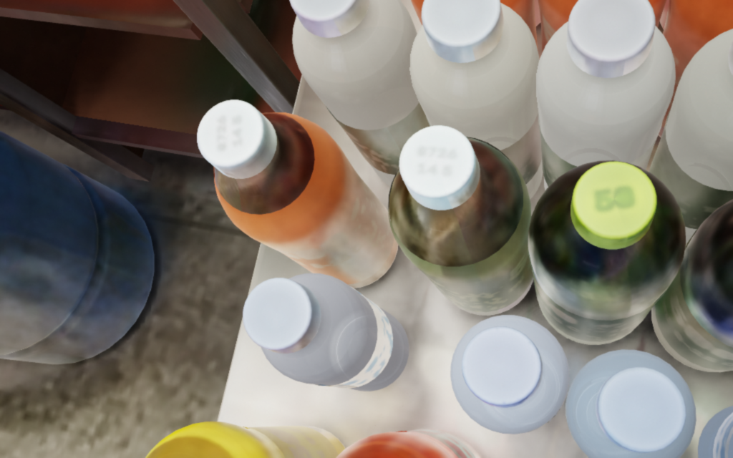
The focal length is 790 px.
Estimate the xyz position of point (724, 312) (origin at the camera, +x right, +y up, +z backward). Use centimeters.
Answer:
(14.4, -3.3, -31.8)

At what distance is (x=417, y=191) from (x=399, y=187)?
4.2 centimetres

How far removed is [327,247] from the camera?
41.7 centimetres

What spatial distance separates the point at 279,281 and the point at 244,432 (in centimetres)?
7.3

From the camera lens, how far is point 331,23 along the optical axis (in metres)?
0.334

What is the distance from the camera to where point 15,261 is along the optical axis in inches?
34.04

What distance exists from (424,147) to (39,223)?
0.704 m

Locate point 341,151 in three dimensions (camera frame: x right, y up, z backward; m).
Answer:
(-0.013, 0.039, -0.395)

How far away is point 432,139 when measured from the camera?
1.015 feet

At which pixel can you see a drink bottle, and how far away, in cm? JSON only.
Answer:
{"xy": [477, 202], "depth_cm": 32.9}

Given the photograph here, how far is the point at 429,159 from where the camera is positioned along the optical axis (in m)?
0.308

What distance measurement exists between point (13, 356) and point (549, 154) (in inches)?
33.54

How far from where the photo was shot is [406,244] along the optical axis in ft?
1.176

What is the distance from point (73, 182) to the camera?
39.50 inches

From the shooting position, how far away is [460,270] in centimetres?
35.7

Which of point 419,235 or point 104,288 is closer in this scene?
point 419,235

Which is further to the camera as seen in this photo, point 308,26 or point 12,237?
point 12,237

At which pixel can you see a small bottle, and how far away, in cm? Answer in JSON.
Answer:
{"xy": [648, 414], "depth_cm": 30.0}

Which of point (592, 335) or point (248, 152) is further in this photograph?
point (592, 335)
